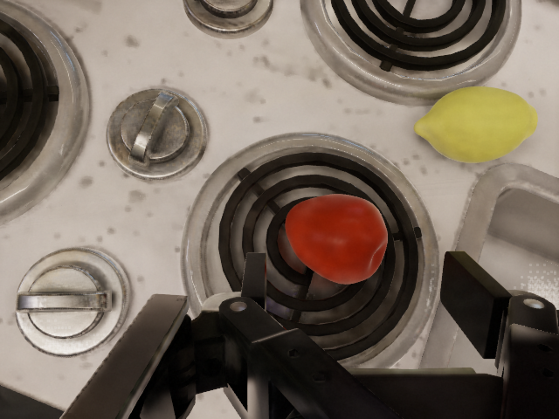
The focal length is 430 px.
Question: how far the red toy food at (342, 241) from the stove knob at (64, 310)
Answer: Around 0.131 m.

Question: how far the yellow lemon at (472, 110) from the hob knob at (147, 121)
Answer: Around 0.162 m.

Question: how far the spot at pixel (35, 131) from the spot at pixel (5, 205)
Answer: Around 0.039 m.

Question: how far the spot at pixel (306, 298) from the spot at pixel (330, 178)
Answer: Around 0.062 m.

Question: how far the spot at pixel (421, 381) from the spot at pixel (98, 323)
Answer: Around 0.166 m.

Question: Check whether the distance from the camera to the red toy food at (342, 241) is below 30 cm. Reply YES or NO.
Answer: YES.

